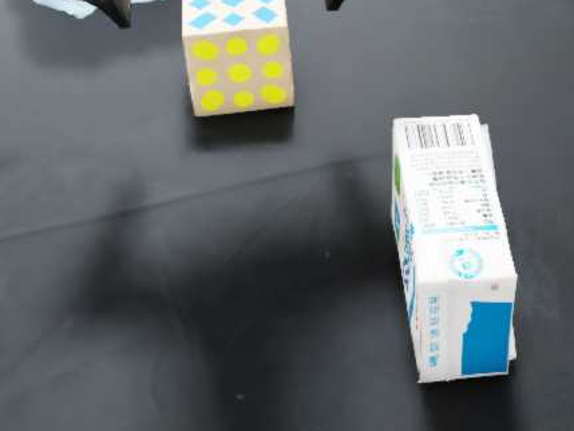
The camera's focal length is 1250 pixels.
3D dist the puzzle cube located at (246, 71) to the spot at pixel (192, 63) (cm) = 3.0
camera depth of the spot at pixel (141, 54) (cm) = 74.6
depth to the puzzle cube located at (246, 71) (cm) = 67.9
